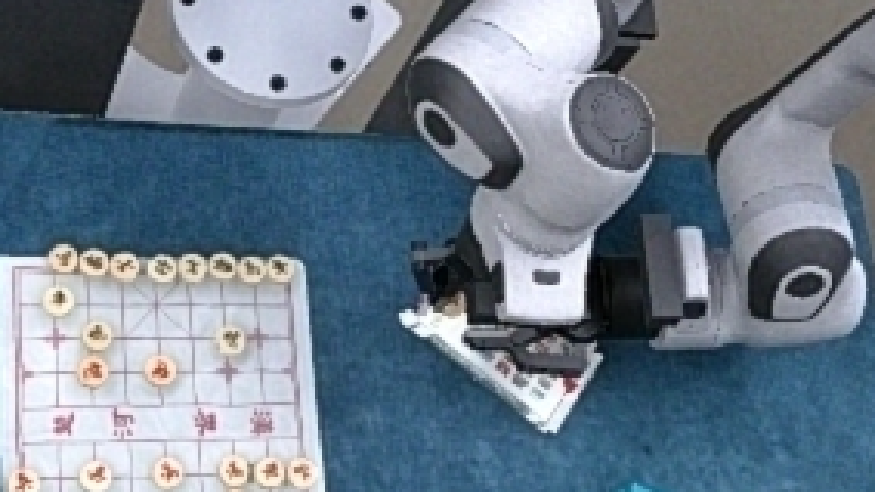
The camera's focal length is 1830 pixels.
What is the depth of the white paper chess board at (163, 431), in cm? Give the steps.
True size ≈ 26.5 cm
Edges: (0, 436), (317, 428)
Size in the image = √((317 − 0)² + (436 − 428)²) = 317 px
Distance = focal length × true size ÷ size in the image = 1830 × 26.5 ÷ 317 = 153.0 cm
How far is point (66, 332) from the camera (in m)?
1.53
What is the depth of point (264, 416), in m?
1.55
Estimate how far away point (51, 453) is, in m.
1.48
